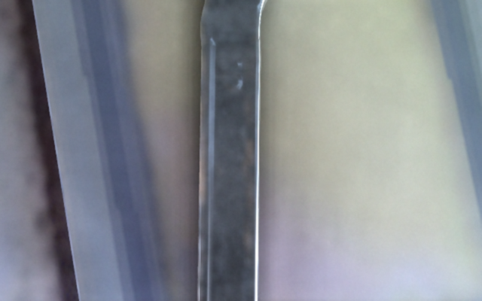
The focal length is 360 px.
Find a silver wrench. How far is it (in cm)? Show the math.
Position in the image: (227, 186)
Edge pixels: (199, 149), (259, 151)
Apparent size = sqrt((259 - 199)^2 + (151 - 149)^2) = 60 px
Physical size: about 1.6 cm
Distance = focal length * physical size / apparent size = 360 * 1.6 / 60 = 9.6 cm
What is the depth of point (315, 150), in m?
0.101
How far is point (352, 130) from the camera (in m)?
0.102
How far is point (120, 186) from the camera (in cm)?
10.0
